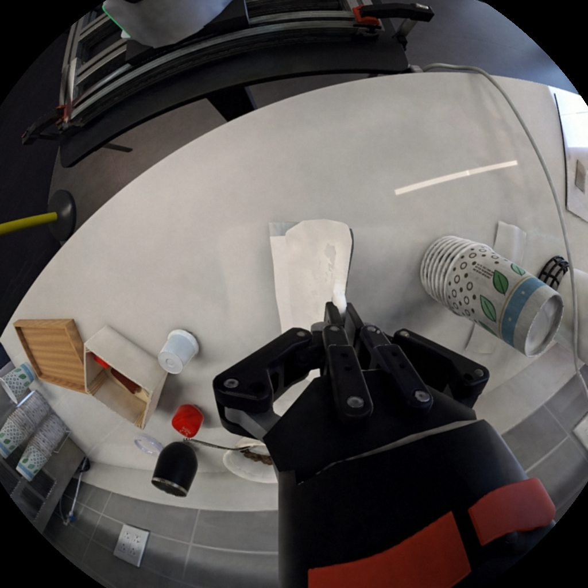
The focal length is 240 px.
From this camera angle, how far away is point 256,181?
244 mm

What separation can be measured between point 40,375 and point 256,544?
673 mm

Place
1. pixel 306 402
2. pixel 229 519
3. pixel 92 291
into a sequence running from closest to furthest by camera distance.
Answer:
1. pixel 306 402
2. pixel 92 291
3. pixel 229 519

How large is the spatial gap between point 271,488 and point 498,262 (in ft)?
1.811

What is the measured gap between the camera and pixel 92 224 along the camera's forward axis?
0.253 m

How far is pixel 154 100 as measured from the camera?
225mm

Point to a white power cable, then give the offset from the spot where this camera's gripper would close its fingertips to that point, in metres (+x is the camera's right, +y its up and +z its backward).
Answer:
(436, 65), offset (0.166, 0.330, -0.007)

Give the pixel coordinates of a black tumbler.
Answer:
(175, 479)

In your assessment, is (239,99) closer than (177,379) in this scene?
No

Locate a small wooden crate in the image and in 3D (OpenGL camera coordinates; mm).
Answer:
[134,356], at (-244, -96, -304)

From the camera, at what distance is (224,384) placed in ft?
0.267

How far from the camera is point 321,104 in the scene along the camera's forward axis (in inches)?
8.24

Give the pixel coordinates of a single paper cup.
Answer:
(33,373)

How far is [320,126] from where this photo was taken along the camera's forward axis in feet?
0.721

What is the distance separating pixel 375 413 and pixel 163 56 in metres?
0.416

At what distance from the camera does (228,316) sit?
0.994ft

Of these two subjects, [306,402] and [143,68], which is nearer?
[306,402]

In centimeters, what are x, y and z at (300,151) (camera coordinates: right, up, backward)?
(0.7, 15.6, -23.1)

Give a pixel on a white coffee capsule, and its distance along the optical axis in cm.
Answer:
(184,347), 28.7 cm

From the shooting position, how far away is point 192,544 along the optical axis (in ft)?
0.922

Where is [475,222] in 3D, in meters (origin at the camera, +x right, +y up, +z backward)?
(0.247, 0.098, -0.253)

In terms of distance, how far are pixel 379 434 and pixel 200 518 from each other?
1.961 feet
